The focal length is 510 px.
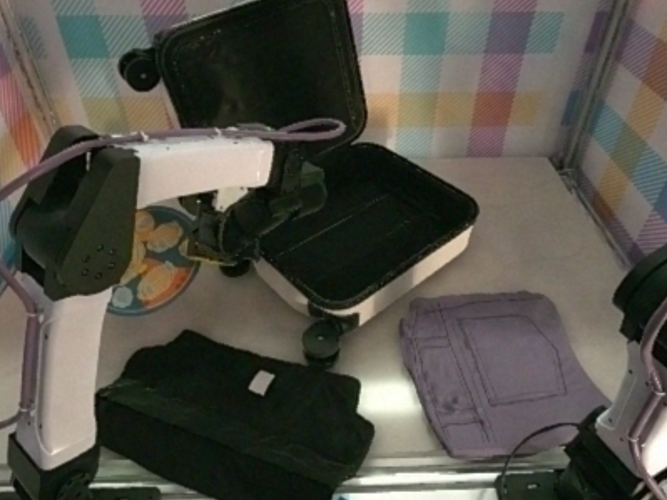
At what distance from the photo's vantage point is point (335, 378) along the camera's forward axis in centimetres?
75.0

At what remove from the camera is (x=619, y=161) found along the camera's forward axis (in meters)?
1.05

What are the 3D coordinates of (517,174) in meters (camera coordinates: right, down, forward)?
(0.426, -0.177, 1.155)

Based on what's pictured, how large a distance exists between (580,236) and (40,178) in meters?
0.93

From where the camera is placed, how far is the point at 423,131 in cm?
117.0

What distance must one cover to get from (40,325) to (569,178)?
1.12m

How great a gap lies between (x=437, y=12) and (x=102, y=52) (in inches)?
27.22

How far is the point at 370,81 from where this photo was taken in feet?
3.55

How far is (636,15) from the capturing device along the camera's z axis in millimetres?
958

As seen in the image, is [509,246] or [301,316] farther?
[509,246]

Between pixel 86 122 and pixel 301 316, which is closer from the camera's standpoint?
pixel 301 316

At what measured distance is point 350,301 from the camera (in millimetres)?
748

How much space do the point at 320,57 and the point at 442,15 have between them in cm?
27.5

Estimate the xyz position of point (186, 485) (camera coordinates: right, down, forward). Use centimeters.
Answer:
(-18.1, 28.7, 65.1)

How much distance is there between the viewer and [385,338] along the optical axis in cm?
82.4

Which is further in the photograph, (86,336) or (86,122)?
(86,122)

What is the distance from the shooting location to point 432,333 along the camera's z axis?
80.2 cm
